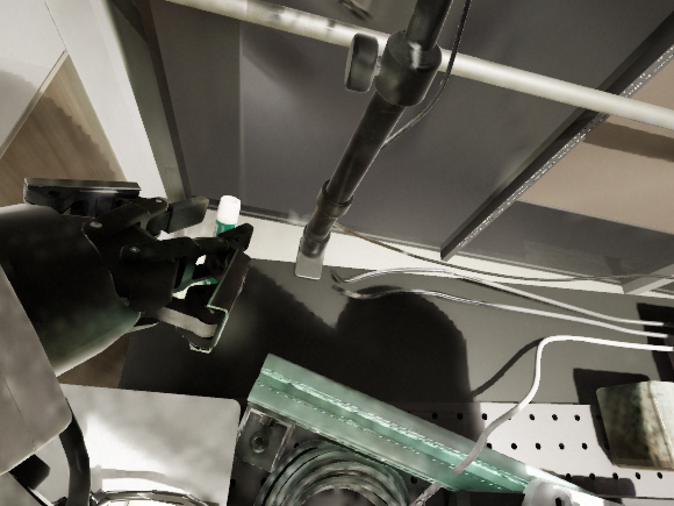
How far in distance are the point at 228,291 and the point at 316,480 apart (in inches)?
7.65

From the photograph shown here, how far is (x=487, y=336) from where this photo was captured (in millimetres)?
405

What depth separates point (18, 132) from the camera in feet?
1.656

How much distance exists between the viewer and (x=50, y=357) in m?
0.139

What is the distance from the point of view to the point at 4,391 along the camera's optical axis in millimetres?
78

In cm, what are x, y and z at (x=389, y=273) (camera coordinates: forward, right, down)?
(41.6, 5.9, 2.3)

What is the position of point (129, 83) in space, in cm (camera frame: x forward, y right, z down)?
(83.6, -46.4, -37.9)

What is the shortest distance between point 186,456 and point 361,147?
0.255 metres

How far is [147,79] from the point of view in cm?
92.2

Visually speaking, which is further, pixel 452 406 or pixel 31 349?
pixel 452 406

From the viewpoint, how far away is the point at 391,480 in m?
0.307

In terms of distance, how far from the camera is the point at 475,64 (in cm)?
73.0

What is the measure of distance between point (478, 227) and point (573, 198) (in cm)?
30.4

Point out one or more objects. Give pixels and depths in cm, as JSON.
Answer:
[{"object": "small box", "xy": [661, 414], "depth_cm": 32.2}, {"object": "cable coil", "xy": [381, 482], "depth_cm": 30.4}]

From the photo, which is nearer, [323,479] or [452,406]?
[323,479]

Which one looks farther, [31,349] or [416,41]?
[416,41]

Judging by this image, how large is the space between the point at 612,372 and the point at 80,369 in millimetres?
946

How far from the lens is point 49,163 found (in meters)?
0.580
